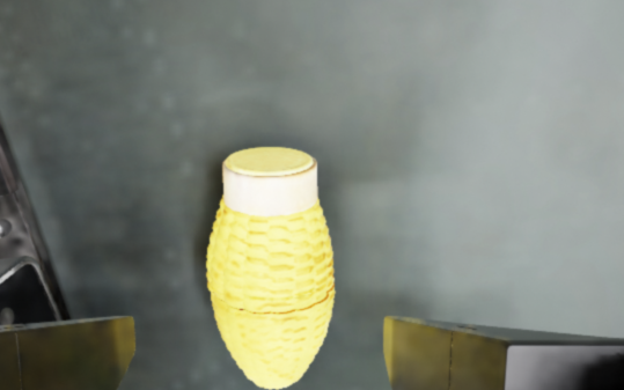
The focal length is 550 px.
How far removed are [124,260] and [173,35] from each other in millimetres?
81

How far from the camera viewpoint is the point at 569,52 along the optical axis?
0.529ft

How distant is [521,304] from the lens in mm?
192

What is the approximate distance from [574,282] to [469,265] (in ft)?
0.118

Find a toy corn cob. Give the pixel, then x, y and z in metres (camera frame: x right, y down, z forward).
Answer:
(268,267), at (-0.012, 0.020, 0.151)

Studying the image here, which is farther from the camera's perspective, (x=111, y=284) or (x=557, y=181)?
(x=111, y=284)

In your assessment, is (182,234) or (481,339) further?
(182,234)

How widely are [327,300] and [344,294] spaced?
0.032 metres

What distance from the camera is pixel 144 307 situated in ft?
0.661

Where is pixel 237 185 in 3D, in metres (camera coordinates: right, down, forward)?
(-0.020, -0.003, 0.150)

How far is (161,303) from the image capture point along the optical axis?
20.0cm

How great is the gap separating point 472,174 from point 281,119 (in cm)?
6.3

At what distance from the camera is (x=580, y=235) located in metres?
0.181

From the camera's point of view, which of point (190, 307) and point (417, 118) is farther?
point (190, 307)

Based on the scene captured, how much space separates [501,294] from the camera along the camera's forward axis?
0.626 feet

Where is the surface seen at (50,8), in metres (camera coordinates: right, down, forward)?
(-0.079, -0.056, 0.165)

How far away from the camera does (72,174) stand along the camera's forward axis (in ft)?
0.604

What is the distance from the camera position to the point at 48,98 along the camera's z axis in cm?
17.5
